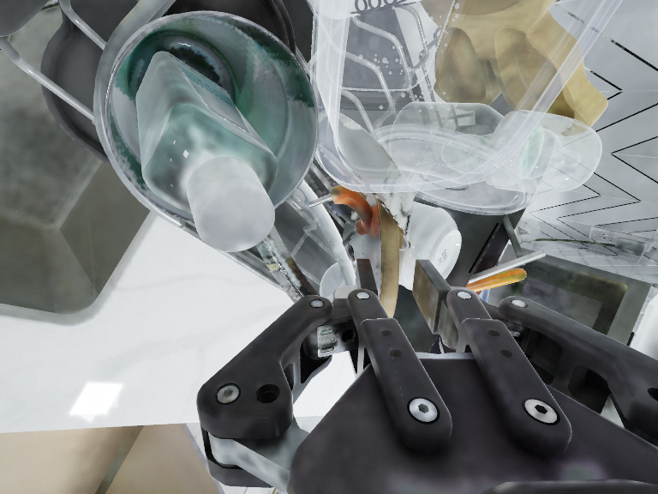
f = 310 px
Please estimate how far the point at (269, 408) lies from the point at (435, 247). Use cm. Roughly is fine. 21
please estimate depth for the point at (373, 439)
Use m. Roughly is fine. 0.07
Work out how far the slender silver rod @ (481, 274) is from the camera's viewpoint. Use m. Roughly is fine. 0.33
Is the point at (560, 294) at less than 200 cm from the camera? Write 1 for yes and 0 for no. 1
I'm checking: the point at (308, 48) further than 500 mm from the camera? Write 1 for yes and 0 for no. 0
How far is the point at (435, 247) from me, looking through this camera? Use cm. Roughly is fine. 26
